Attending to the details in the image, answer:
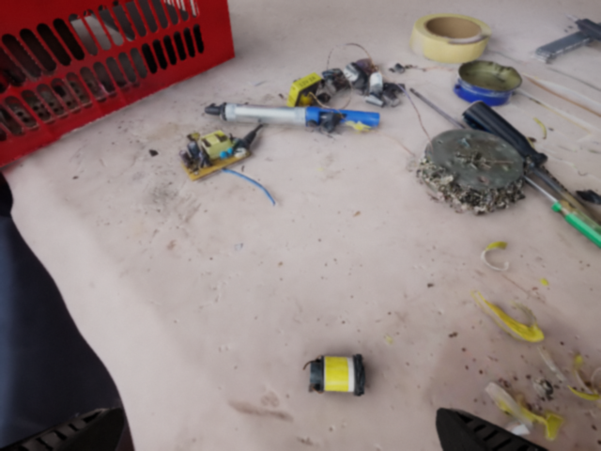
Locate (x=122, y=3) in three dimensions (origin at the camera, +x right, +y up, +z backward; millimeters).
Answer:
(-166, 207, -263)

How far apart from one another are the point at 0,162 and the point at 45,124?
0.053 meters

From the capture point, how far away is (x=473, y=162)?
8.84 inches

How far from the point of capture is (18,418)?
0.601ft

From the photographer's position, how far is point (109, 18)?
0.363 metres

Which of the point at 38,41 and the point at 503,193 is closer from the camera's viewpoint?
the point at 503,193

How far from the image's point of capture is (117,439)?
8.2 cm

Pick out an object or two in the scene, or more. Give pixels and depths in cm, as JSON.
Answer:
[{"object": "small yellow coil", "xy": [342, 378], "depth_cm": 14.5}, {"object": "grey magnet disc", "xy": [479, 157], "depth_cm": 22.6}, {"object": "small circuit board", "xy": [224, 146], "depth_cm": 26.3}, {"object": "yellow tape scrap", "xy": [523, 332], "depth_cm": 16.8}, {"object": "red plastic basket", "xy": [24, 9], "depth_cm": 22.1}]

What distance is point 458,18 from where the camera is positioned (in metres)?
0.387

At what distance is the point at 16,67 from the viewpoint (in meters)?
0.245

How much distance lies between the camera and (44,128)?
0.275 meters

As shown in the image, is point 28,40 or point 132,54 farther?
point 132,54

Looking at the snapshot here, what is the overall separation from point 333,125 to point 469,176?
0.129 meters

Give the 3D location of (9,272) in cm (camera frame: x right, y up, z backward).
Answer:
(-23.6, -3.9, -22.9)

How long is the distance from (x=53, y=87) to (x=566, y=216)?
1.480ft

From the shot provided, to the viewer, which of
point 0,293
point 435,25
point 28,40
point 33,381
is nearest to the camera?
point 33,381

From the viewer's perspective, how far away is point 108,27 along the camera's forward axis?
1.050 ft

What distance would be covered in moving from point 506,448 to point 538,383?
0.130 m
